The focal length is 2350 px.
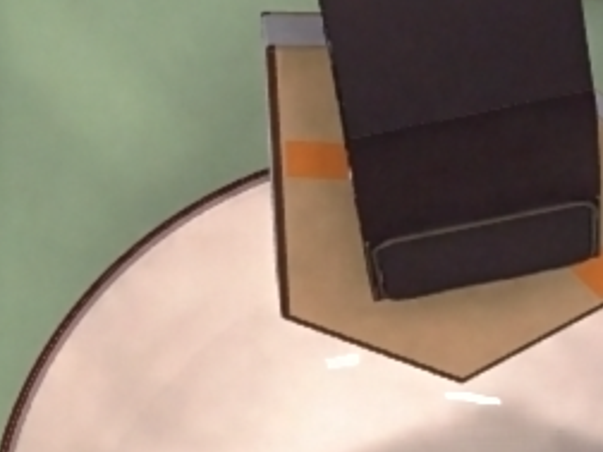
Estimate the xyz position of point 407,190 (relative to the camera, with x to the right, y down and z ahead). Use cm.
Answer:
(1.1, -0.4, 24.6)

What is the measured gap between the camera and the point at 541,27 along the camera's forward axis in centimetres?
22.7

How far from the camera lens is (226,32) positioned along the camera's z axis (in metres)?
0.405

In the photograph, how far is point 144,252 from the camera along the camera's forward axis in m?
0.312

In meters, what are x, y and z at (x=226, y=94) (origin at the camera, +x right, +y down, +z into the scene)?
(-0.013, -0.022, 0.399)

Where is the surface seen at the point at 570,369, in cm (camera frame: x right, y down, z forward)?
(4.0, 2.1, 34.8)

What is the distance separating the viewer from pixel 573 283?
282 millimetres

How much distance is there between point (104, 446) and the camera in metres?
0.332

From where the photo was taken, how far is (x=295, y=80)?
26.2 cm

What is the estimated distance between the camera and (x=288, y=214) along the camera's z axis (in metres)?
0.272

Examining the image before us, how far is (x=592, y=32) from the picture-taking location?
408 mm

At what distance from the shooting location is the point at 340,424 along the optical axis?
1.159ft
